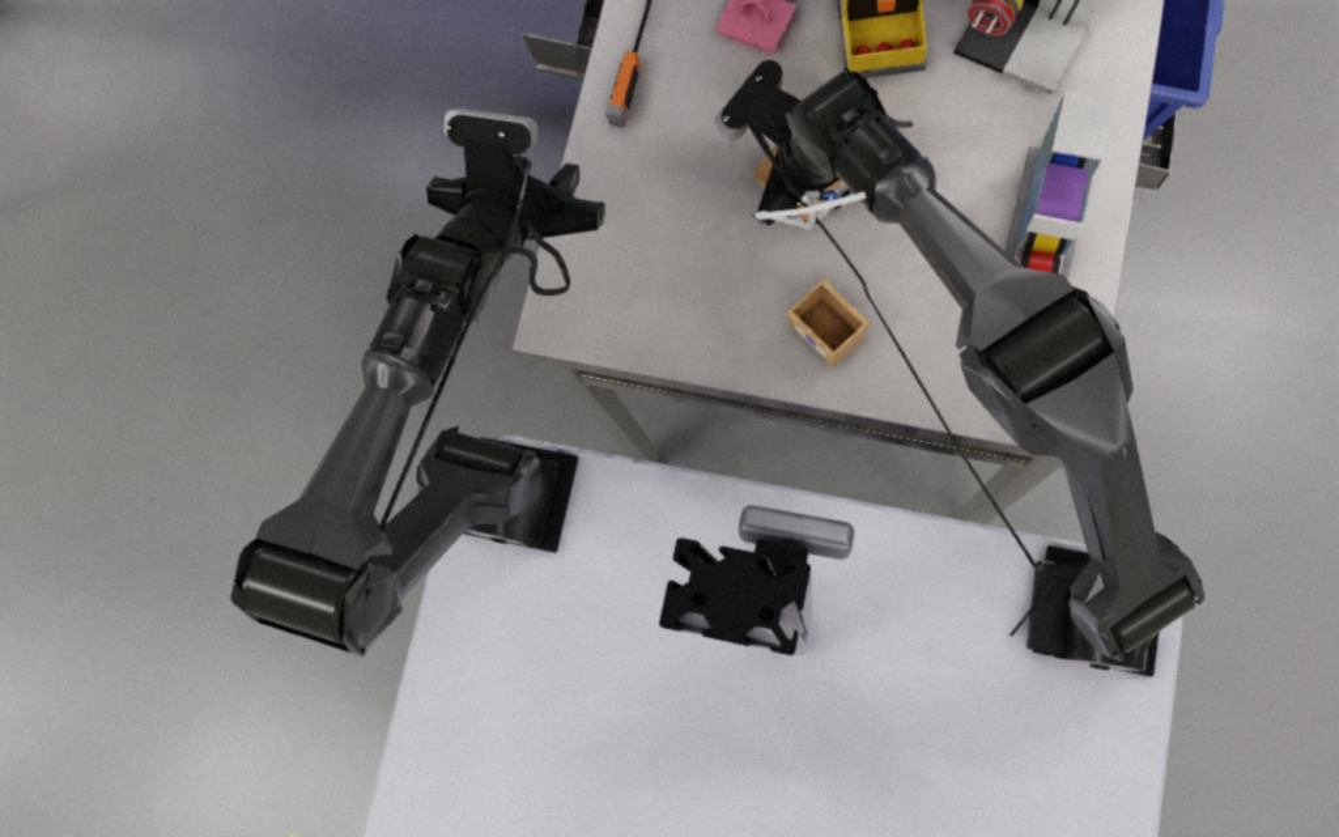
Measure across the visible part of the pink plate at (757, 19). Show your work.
Real size ≈ 7.2 cm
Opposite edges: (725, 7), (785, 30)
Apparent size = √((785 − 725)² + (30 − 7)²) = 64 px
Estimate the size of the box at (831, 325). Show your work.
Real size ≈ 7.3 cm
Opposite edges: (802, 296), (853, 347)
Apparent size = √((853 − 802)² + (347 − 296)²) = 72 px
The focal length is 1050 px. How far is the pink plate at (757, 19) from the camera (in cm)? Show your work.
Depth = focal length × real size ÷ apparent size = 1050 × 7.2 ÷ 64 = 118.1 cm
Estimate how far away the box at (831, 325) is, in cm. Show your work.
Depth = focal length × real size ÷ apparent size = 1050 × 7.3 ÷ 72 = 106.5 cm
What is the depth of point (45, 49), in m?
2.27
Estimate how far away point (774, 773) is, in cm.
103.5
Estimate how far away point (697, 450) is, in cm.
188.7
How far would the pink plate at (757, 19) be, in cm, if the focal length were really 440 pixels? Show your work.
Depth = focal length × real size ÷ apparent size = 440 × 7.2 ÷ 64 = 49.5 cm
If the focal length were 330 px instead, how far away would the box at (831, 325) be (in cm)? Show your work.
Depth = focal length × real size ÷ apparent size = 330 × 7.3 ÷ 72 = 33.5 cm
